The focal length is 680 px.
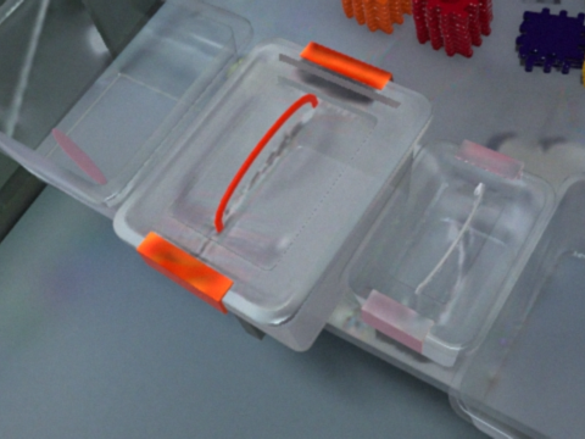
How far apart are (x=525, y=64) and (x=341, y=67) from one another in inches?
7.36

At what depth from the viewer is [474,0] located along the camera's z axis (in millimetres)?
539

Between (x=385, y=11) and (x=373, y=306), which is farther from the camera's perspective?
(x=385, y=11)

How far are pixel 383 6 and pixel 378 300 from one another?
0.289 m

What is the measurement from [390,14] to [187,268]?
0.324 metres

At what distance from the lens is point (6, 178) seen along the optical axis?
1.164 m

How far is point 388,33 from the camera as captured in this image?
0.600 m

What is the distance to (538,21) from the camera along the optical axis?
0.559 meters

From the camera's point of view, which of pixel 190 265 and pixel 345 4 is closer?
pixel 190 265

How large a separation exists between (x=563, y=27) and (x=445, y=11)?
10.0 centimetres

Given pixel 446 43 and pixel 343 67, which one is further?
pixel 446 43

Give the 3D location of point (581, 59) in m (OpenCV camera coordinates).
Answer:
(0.229, -0.126, 0.535)

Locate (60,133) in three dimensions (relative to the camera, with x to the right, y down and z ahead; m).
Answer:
(-0.159, -0.059, 0.466)

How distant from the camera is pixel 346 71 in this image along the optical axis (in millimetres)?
447

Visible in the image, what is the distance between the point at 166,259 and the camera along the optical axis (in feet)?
1.319

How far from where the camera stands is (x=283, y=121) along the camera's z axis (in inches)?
16.41

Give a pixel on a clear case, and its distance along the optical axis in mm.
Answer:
(291, 215), 413 mm

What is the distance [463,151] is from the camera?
1.418ft

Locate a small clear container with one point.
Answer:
(407, 320)
